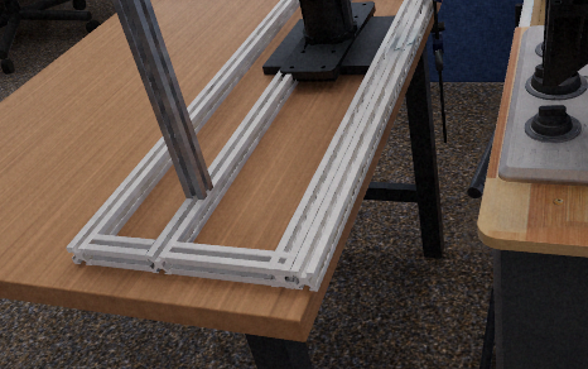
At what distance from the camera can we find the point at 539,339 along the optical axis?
0.623m

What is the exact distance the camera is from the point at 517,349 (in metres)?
0.642

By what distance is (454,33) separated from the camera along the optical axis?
1611 millimetres

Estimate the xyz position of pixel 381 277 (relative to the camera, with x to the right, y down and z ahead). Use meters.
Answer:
(0.167, 0.176, 1.232)

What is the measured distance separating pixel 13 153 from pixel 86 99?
0.416 feet

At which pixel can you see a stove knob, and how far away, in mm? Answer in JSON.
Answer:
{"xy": [548, 115], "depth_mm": 573}

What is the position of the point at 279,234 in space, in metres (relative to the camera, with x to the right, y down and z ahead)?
(-0.012, 0.043, 0.564)

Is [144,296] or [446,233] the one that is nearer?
[144,296]

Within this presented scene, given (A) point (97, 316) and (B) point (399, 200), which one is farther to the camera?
(A) point (97, 316)

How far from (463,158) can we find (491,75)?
0.304 m

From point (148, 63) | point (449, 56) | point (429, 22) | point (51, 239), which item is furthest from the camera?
point (449, 56)

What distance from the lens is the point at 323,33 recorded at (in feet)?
2.601

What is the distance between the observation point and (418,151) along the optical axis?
1.099m

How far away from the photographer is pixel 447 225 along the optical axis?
1309 millimetres

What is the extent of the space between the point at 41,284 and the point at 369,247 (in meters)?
0.821

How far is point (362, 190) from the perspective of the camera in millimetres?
615

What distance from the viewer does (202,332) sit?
1.213 metres

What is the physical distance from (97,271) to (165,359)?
654 mm
